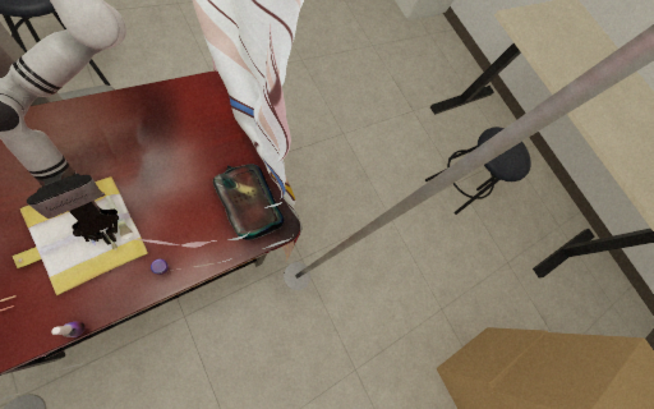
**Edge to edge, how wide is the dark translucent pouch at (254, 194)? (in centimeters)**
The span of the dark translucent pouch at (254, 194) from edge to edge is 13.5 cm.

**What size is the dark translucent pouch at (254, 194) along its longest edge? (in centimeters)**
The span of the dark translucent pouch at (254, 194) along its longest direction is 21.0 cm.

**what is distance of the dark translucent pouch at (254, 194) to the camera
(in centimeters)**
The camera sees the dark translucent pouch at (254, 194) at a depth of 83.2 cm.

